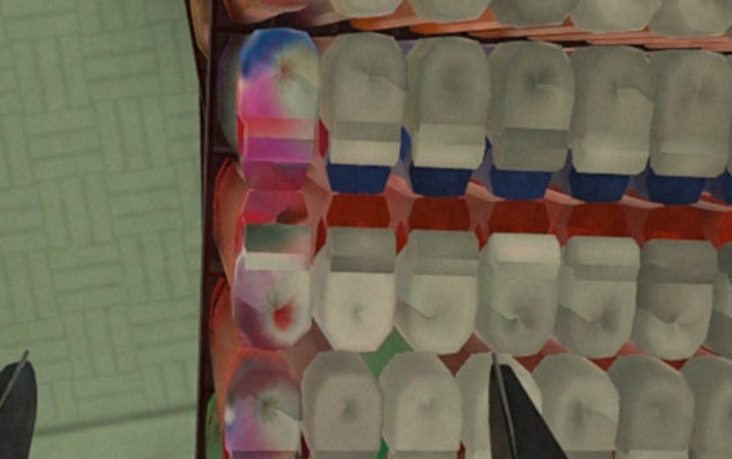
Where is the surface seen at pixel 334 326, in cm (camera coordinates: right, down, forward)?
(-0.5, 1.5, 17.0)

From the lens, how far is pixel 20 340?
1.335 ft

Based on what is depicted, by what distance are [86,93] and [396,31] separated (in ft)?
0.624

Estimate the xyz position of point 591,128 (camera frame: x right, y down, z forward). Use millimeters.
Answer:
(33, -15, 172)

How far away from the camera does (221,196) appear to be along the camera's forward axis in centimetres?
21.9

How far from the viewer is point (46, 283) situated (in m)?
0.405

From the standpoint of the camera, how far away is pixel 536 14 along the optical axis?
16.8cm

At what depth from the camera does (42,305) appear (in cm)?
40.6

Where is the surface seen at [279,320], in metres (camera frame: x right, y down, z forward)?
(-0.013, 0.013, 0.169)

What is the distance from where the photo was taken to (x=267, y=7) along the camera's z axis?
0.166m

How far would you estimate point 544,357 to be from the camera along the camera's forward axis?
0.619 ft

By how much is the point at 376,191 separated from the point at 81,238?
253 millimetres

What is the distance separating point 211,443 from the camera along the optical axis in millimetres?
222

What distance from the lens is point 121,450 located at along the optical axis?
1.373ft
